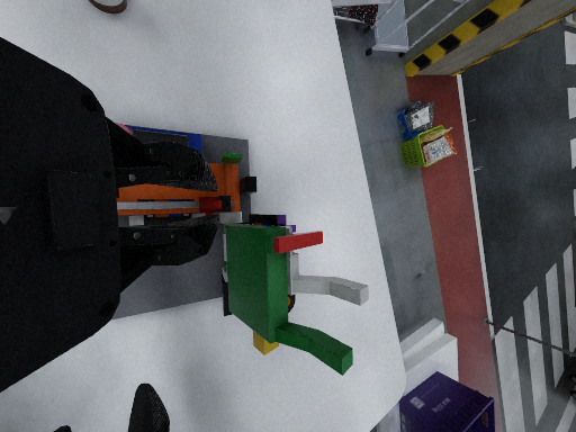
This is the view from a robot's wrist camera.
Tell me the distance between the camera and the green basket at (440, 143). Reply in plain English. -> From the look of it, the green basket at (440, 143) is 143.6 centimetres from the camera.
Less than 60 centimetres from the camera: is that where the white metal rack at (384, 28) is? True or false? -> false
Compute the depth of point (342, 200) in camera coordinates. Reply in plain English. -> The camera's distance to point (342, 200) comes out to 37.4 centimetres.
Can you tell me which is farther away, the light grey bent bar at (309, 285) or the long grey rod at (169, 204)? Reply in plain English. -> For the light grey bent bar at (309, 285) versus the long grey rod at (169, 204), the deeper object is the long grey rod.
Looking at this photo, what's the depth of point (424, 140)? Reply in plain English. -> Measured from the camera, point (424, 140) is 145.6 centimetres away.
Estimate depth: the green angular plate at (257, 306). Reply in plain English. -> The z-distance from the camera to the green angular plate at (257, 306) is 17.2 centimetres.
